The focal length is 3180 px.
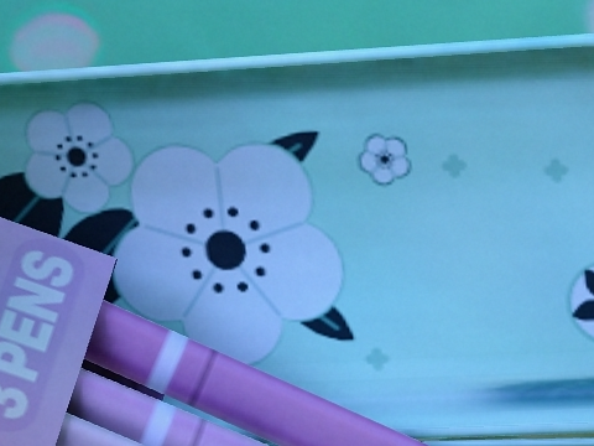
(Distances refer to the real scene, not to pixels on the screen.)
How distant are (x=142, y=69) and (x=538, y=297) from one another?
8.5cm

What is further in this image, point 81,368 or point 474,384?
point 474,384

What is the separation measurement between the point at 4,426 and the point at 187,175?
0.264ft

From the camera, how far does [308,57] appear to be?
0.574 meters

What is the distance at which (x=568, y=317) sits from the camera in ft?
1.942

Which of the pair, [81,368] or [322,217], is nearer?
[81,368]

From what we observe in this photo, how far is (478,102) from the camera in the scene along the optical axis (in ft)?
1.917

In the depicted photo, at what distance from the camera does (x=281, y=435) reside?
1.881ft

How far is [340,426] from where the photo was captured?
57.3 centimetres

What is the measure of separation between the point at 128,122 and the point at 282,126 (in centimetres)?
3.0

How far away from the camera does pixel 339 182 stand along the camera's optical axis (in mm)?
595

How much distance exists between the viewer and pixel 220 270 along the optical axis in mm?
606

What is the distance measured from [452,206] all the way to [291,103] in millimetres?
36

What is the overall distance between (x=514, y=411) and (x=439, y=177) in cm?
4.6

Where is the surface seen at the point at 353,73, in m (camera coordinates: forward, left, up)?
(0.588, -0.010, 0.028)

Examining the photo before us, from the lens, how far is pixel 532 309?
0.593m

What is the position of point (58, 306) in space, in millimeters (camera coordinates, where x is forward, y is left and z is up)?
(566, 42, -15)

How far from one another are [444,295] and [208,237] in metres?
0.047

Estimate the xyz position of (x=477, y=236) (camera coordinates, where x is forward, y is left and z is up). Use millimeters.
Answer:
(592, -34, -2)

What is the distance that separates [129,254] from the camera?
60.9cm
